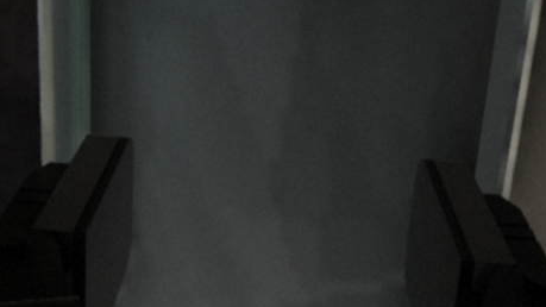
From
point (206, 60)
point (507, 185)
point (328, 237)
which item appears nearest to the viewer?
point (507, 185)

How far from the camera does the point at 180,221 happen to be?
0.24 metres

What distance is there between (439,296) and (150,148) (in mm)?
113

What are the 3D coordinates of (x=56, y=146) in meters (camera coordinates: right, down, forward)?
(-0.043, -0.001, 0.204)

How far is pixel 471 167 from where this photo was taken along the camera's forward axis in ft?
0.77

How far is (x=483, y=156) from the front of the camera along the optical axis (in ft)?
0.62

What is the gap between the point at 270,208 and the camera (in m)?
0.24

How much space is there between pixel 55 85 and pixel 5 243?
89 mm

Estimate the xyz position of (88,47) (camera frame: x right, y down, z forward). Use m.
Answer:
(-0.040, -0.023, 0.223)

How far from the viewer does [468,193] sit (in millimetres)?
143

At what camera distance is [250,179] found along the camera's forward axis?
23.7 centimetres

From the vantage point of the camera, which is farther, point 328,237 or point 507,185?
point 328,237

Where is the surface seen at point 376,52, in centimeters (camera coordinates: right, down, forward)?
(2.2, -2.2, 22.3)

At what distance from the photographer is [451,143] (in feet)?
0.76

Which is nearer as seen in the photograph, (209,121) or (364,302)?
(209,121)

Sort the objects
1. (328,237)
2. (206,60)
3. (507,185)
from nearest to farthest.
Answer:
(507,185) → (206,60) → (328,237)

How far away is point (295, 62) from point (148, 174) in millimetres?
44

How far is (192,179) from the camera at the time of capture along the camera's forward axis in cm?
23.8

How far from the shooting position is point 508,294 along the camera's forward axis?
0.11 meters

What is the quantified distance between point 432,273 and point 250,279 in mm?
114

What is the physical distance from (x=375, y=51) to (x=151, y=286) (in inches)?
3.19

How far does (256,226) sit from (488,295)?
0.437 ft
